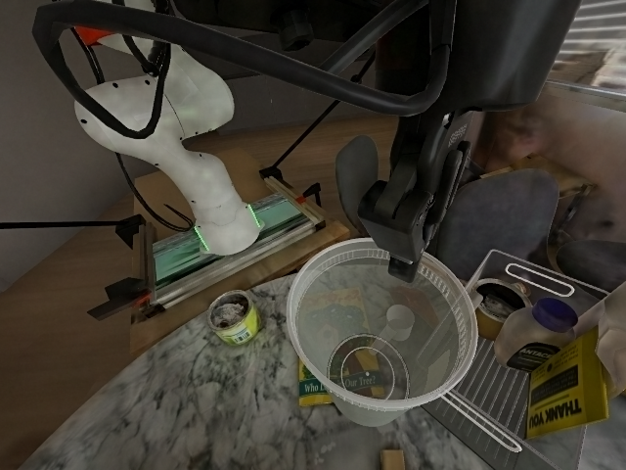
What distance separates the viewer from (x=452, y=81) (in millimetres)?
79

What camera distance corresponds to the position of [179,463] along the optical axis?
1.076 ft

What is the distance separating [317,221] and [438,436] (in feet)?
1.75

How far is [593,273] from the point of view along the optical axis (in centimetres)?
68.7

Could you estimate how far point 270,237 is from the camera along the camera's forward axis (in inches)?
26.10

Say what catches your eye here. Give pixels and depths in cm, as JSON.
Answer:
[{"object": "plastic cup", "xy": [348, 285], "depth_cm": 20.9}, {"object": "yellow packet", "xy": [560, 403], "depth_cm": 21.4}, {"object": "round container", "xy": [216, 310], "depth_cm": 45.2}, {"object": "bottle", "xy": [517, 333], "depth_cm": 27.0}]

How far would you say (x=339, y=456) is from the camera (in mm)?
294

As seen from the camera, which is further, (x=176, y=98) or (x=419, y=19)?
(x=176, y=98)

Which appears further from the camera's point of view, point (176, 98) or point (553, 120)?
point (553, 120)

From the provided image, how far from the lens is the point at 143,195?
44.69 inches

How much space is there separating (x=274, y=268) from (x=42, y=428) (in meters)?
1.44

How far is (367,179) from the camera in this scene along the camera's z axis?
1.10 m

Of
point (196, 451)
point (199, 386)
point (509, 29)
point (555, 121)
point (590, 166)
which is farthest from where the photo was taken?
point (555, 121)

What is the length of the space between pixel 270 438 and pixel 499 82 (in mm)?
444

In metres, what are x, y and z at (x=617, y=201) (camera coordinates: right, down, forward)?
(1.542, -0.168, 0.979)

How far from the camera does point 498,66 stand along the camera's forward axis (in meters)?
0.07

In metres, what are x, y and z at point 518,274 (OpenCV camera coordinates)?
(0.749, 0.143, 0.735)

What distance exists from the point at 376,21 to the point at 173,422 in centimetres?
51.9
